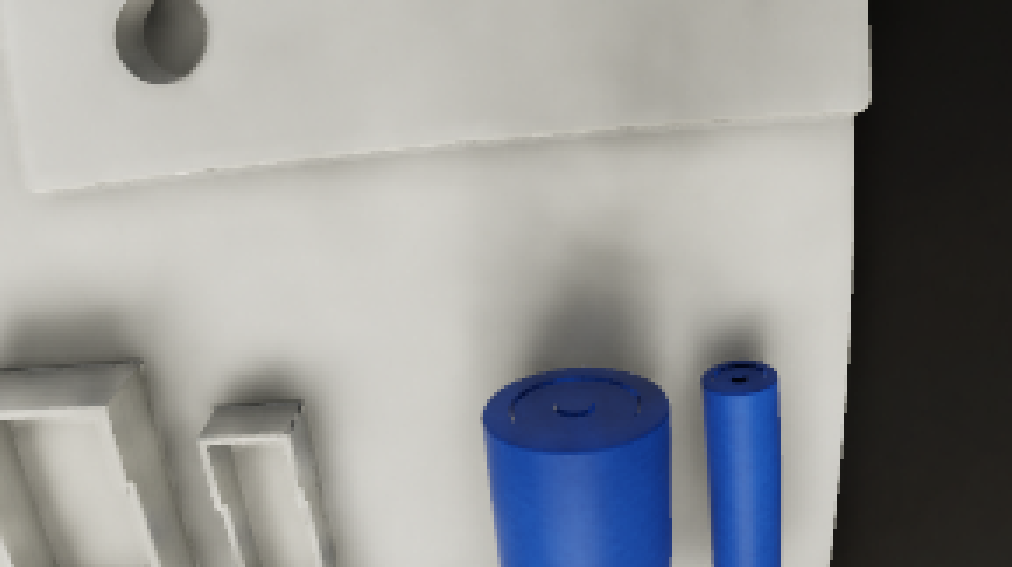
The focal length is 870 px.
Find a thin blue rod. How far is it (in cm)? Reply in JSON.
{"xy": [744, 432], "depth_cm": 15.6}
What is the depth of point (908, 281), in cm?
17.2
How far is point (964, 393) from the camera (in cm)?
18.1
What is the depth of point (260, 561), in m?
0.178
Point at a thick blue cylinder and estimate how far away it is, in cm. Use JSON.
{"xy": [579, 467], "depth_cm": 13.6}
